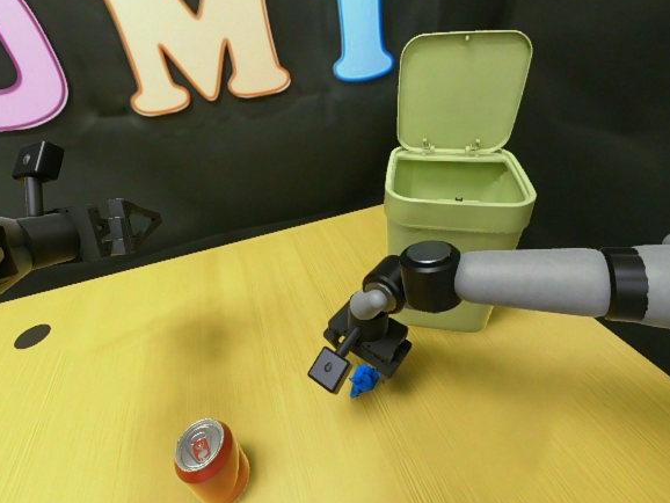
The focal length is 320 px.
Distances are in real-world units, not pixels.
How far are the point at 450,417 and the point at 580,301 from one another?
31.0 centimetres

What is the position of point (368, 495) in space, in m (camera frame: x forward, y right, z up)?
(0.439, 0.044, -0.309)

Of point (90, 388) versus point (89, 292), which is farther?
point (89, 292)

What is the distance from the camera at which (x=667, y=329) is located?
886 millimetres

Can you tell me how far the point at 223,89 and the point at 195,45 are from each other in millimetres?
102

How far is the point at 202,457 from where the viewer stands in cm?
38.5

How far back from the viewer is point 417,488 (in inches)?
17.29

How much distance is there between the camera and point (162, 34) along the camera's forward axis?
0.640 meters

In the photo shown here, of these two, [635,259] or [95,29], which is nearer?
[635,259]

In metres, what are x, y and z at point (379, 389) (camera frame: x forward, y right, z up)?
(0.540, 0.074, -0.221)

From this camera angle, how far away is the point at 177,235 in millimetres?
920

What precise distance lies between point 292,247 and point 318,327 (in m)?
0.267

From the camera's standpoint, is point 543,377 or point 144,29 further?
point 144,29

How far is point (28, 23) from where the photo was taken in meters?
0.563

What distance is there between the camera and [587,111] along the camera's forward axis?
2.757ft

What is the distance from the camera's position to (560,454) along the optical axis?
452 mm

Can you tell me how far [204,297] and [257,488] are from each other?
395 mm
